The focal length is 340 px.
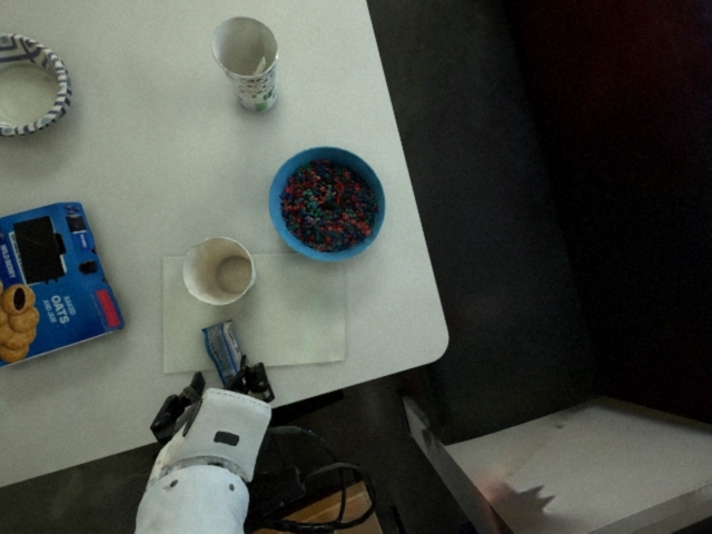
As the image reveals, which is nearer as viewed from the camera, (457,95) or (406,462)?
(457,95)

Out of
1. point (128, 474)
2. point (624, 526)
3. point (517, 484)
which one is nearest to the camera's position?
point (624, 526)

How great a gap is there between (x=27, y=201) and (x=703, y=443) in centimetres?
123.3

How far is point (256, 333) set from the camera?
541mm

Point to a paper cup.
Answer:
(217,275)

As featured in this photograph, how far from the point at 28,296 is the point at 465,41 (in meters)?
1.08

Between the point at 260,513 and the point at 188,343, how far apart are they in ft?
0.88

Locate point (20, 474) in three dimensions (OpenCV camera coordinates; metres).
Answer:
(-0.482, 0.298, 0.485)

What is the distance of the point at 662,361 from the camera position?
73.9cm

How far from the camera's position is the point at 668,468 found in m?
0.59

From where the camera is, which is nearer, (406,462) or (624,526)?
(624,526)

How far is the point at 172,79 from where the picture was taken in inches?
21.74

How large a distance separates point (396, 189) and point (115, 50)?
0.51 m

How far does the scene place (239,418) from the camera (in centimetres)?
30.4

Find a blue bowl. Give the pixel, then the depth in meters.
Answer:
[362, 167], 0.528 meters

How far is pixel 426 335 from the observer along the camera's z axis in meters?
0.58

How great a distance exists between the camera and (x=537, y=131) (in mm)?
908

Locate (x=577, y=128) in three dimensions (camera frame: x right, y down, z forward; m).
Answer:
(0.529, -0.330, 0.804)

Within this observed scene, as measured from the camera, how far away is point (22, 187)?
51.1 cm
